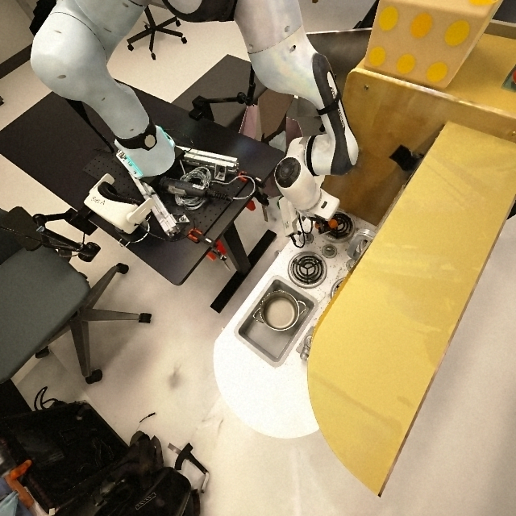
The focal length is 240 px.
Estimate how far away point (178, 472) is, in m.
1.078
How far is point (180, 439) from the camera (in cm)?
116.7
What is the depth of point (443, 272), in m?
0.369
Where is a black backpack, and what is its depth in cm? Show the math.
Position in the image: (121, 480)
Endpoints: (115, 463), (148, 487)
Apparent size = sqrt((148 - 115)^2 + (487 - 463)^2) = 41 px
True size: about 16.2 cm
Distance = focal length * true size / apparent size = 240 * 16.2 / 41 = 94.8 cm
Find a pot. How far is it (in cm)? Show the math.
Position in the image: (284, 318)
Endpoints: (262, 300), (295, 322)
Apparent size = sqrt((295 - 262)^2 + (322 - 300)^2) = 40 px
True size: about 13.0 cm
Distance = focal length * true size / apparent size = 240 * 13.0 / 40 = 78.0 cm
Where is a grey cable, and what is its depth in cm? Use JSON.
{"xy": [191, 176], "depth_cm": 83.1}
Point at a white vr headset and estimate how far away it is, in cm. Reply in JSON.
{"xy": [114, 210], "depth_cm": 64.8}
